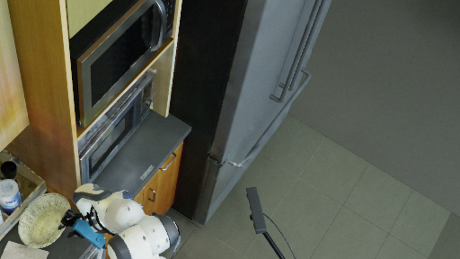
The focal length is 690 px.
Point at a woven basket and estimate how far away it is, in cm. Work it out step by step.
Position in the image: (33, 238)
Opposite edges: (27, 245), (60, 195)
Size in the image = sqrt((60 - 27)**2 + (245 - 195)**2) = 60 px
Real size ~ 23.5 cm
Depth = focal length * real size / size in the image = 690 * 23.5 / 60 = 270.2 cm
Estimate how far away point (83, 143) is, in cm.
256.8
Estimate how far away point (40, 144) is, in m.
2.441
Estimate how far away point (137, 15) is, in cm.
218.4
